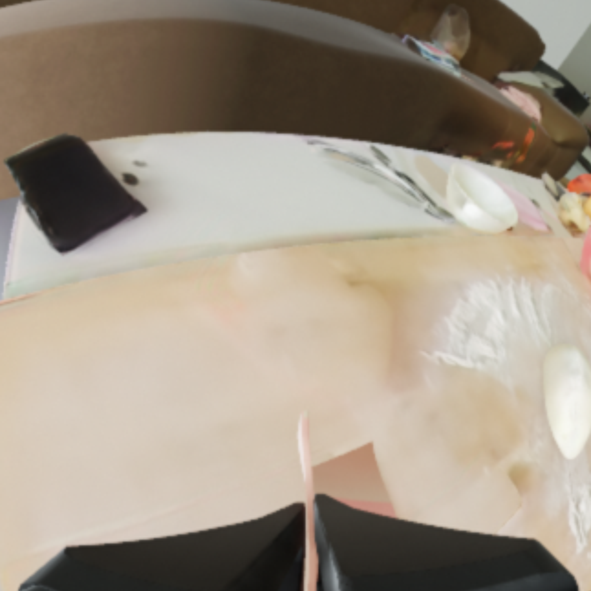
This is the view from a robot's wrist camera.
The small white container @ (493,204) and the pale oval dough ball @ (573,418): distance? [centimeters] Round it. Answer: 31 centimeters
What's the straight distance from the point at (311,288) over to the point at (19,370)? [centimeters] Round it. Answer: 19 centimeters
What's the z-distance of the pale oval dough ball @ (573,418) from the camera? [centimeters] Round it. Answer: 20 centimeters
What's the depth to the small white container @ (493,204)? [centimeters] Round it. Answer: 42 centimeters
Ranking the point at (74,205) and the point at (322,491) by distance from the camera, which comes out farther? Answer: the point at (74,205)
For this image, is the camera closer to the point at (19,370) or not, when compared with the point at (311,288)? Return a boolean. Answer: true
